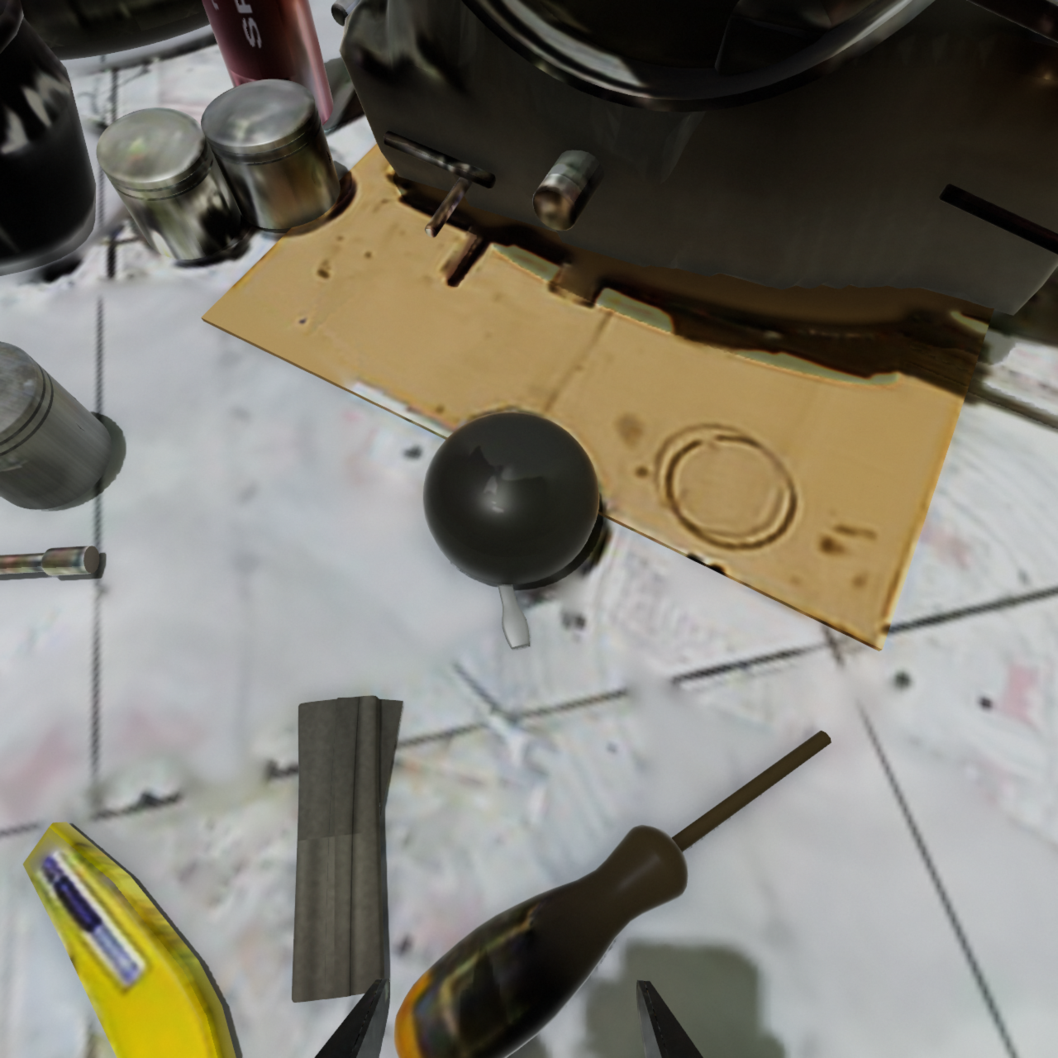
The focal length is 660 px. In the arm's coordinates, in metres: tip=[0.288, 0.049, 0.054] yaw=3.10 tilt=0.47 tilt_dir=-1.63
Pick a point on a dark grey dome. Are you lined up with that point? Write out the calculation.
Dark grey dome: pixel (526, 493)
Going straight down, the gripper lands at: (516, 928)
Gap right in the picture: about 0.004 m
Gap up in the picture: about 0.154 m
Picture right, in the arm's axes = (cos(yaw), sin(yaw)) = (cos(3.10), sin(3.10)) = (-0.999, 0.042)
Picture up, in the arm's axes = (-sin(yaw), cos(yaw)) = (-0.042, -0.999)
Move = gap right * picture right + gap up * picture up = 0.004 * (-0.999, 0.042) + 0.154 * (-0.042, -0.999) = (-0.010, -0.154) m
New position = tip + move = (0.288, 0.049) + (-0.010, -0.154) = (0.278, -0.105) m
Distance to move = sqrt((-0.010)^2 + (-0.154)^2) = 0.154 m
Lined up (within 0.02 m)? 0.154 >= 0.02, so no
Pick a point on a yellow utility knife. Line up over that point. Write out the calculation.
Yellow utility knife: pixel (142, 1011)
Going straight down, the gripper lands at: (516, 928)
Gap right in the picture: about -0.125 m
Gap up in the picture: about -0.025 m
Picture right, in the arm's axes = (cos(yaw), sin(yaw)) = (cos(3.10), sin(3.10)) = (-0.999, 0.042)
Picture up, in the arm's axes = (-sin(yaw), cos(yaw)) = (-0.042, -0.999)
Move = gap right * picture right + gap up * picture up = -0.125 * (-0.999, 0.042) + (-0.025) * (-0.042, -0.999) = (0.126, 0.020) m
New position = tip + move = (0.288, 0.049) + (0.126, 0.020) = (0.414, 0.069) m
Distance to move = sqrt(0.126^2 + 0.020^2) = 0.128 m
Lined up before moving (within 0.02 m)? 0.128 >= 0.02, so no
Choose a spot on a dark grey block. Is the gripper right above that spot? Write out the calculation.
Dark grey block: pixel (349, 736)
Going straight down, the gripper lands at: (516, 928)
Gap right in the picture: about -0.066 m
Gap up in the picture: about 0.063 m
Picture right, in the arm's axes = (cos(yaw), sin(yaw)) = (cos(3.10), sin(3.10)) = (-0.999, 0.042)
Picture up, in the arm's axes = (-sin(yaw), cos(yaw)) = (-0.042, -0.999)
Move = gap right * picture right + gap up * picture up = -0.066 * (-0.999, 0.042) + 0.063 * (-0.042, -0.999) = (0.063, -0.066) m
New position = tip + move = (0.288, 0.049) + (0.063, -0.066) = (0.351, -0.017) m
Distance to move = sqrt(0.063^2 + (-0.066)^2) = 0.091 m
Lined up (within 0.02 m)? 0.091 >= 0.02, so no
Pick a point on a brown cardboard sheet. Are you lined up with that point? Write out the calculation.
Brown cardboard sheet: pixel (826, 446)
Going straight down, the gripper lands at: (516, 928)
Gap right in the picture: about 0.150 m
Gap up in the picture: about 0.198 m
Picture right, in the arm's axes = (cos(yaw), sin(yaw)) = (cos(3.10), sin(3.10)) = (-0.999, 0.042)
Picture up, in the arm's axes = (-sin(yaw), cos(yaw)) = (-0.042, -0.999)
Move = gap right * picture right + gap up * picture up = 0.150 * (-0.999, 0.042) + 0.198 * (-0.042, -0.999) = (-0.158, -0.192) m
New position = tip + move = (0.288, 0.049) + (-0.158, -0.192) = (0.130, -0.143) m
Distance to move = sqrt((-0.158)^2 + (-0.192)^2) = 0.249 m
Lined up (within 0.02 m)? 0.249 >= 0.02, so no
